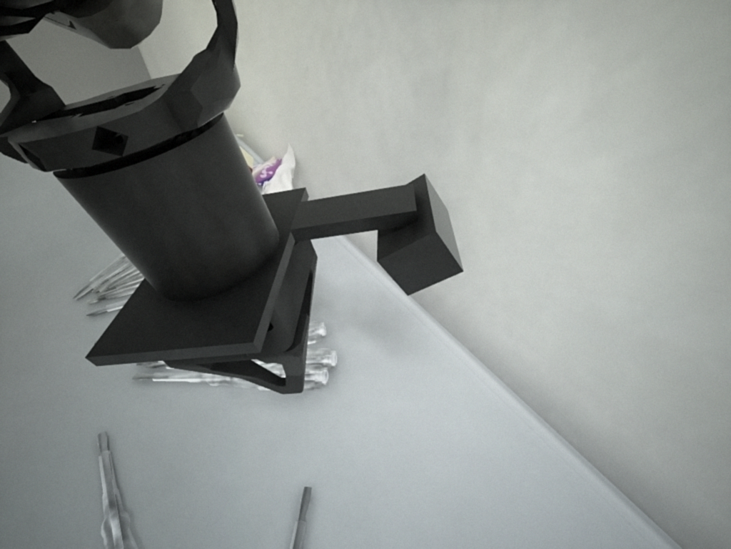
Question: does the screwdriver tester seen at (330, 362) sit closer to the lens than the white tissue seen at (284, 171) does
True or false?
Answer: True

Question: Identify whichever of the spot at (117, 200) and the clear screwdriver seen at (118, 520) lies farther from the camera.
Answer: The clear screwdriver seen at (118, 520)

Question: What is the distance between the camera and the spot at (116, 239)?
Answer: 11.4 centimeters

Question: Does the spot at (271, 302) sit beyond the 6 centimeters mark from the camera? True or false?
Answer: True

Question: Tell me how much more distant the spot at (121, 347) is than the spot at (178, 125).
Answer: 2.5 centimeters

Question: Work out how far the spot at (140, 196) is from the camera's viewpoint.
Answer: 10.1 centimeters

Question: Say the depth of the spot at (0, 78).
Answer: 11.2 centimeters

Question: Length of the straight line joining the white tissue seen at (284, 171) and the clear screwdriver seen at (118, 520)?
Answer: 34.7 centimeters

